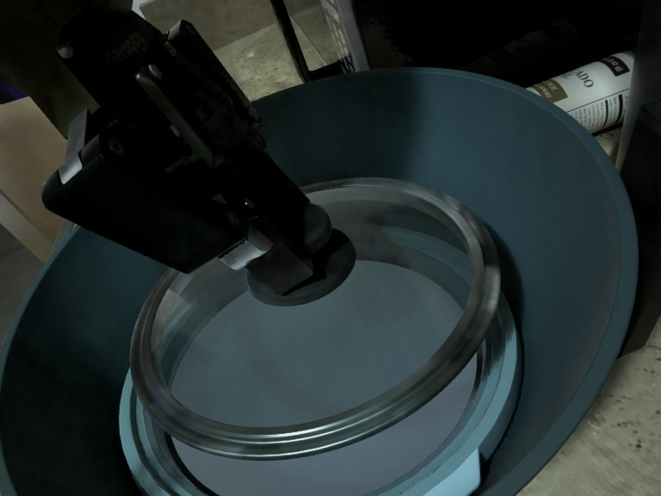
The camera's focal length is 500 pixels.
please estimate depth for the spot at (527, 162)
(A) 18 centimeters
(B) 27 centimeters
(B)
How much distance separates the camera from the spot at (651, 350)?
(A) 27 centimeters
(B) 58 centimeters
(A)
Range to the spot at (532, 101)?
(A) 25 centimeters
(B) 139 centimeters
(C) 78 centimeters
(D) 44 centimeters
(A)
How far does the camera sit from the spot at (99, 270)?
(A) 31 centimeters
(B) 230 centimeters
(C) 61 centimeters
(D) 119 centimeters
(A)
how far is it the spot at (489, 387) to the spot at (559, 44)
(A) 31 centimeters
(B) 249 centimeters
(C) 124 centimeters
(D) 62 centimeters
(A)
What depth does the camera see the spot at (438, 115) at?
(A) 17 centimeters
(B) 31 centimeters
(B)
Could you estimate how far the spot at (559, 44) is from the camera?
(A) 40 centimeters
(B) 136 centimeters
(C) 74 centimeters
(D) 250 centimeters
(A)
